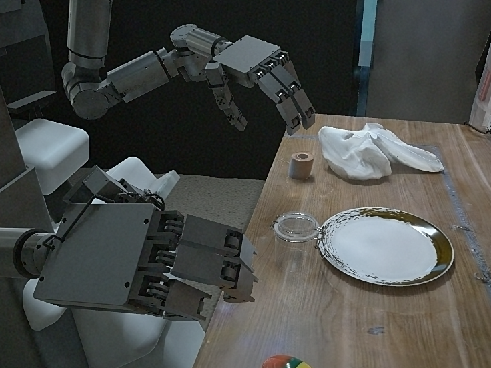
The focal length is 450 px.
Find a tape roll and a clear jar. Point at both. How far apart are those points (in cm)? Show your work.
Tape roll: pixel (297, 165), depth: about 109.5 cm
Clear jar: pixel (289, 242), depth: about 77.5 cm
Gap in the image plane: about 16.6 cm
Depth gap = 109.5 - 77.5 = 32.0 cm
Distance = sqrt(gap in the image plane^2 + depth gap^2) = sqrt(16.6^2 + 32.0^2) = 36.0 cm
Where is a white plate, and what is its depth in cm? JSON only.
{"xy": [384, 254], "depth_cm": 86.8}
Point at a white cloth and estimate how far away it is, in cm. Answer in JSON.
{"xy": [355, 163], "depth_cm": 112.2}
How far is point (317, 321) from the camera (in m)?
0.715
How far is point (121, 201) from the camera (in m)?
0.451
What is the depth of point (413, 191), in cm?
110.0
